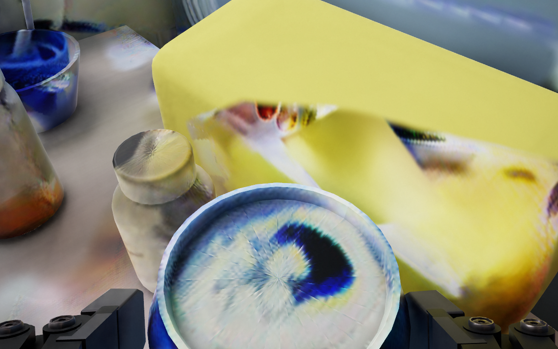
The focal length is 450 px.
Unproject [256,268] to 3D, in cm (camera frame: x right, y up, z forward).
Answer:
(-0.5, -2.3, 10.8)

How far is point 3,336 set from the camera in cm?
8.6

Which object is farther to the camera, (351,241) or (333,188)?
(333,188)

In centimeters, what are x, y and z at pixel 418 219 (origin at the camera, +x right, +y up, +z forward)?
(4.8, -1.5, 15.3)

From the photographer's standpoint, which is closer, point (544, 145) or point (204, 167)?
point (544, 145)

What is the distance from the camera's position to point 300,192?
0.121 m

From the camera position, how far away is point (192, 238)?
0.114 metres

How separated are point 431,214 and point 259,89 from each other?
93 millimetres

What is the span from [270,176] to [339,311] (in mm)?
108

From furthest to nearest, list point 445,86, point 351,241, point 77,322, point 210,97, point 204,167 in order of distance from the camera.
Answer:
point 204,167 → point 210,97 → point 445,86 → point 351,241 → point 77,322

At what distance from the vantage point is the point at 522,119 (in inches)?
6.66

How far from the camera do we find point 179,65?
22.3 cm

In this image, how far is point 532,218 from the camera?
0.481ft

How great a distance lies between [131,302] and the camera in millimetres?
110

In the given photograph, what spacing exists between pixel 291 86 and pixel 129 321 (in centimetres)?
12.4

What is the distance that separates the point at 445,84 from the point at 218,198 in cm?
11.7

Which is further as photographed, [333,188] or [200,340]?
[333,188]

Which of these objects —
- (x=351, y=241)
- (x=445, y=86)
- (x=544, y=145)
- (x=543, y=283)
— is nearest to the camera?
(x=351, y=241)

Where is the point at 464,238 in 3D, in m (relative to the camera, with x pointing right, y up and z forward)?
(0.060, -0.021, 0.146)

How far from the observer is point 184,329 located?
97 millimetres

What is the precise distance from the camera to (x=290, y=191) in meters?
0.122

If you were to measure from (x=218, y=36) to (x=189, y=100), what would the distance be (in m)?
0.037
